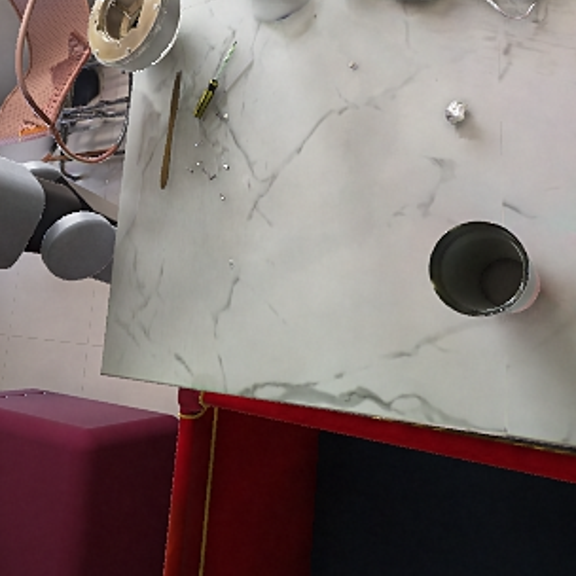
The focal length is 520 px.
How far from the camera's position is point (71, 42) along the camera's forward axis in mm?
2068

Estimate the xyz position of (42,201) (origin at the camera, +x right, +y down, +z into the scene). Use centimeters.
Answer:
(-45.0, -16.4, 94.0)

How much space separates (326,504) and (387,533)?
7.07 inches

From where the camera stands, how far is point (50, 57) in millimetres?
2143

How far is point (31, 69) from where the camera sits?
2209mm

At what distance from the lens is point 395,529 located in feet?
4.702

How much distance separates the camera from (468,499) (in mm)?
1343

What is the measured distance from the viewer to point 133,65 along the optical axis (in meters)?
0.869

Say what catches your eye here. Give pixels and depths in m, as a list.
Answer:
- rocking chair (42, 8): 2.088 m

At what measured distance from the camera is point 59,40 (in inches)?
82.90

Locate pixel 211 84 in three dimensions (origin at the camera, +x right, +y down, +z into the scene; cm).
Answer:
(-13.1, -34.9, 84.7)

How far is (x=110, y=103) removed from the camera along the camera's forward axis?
2208 millimetres
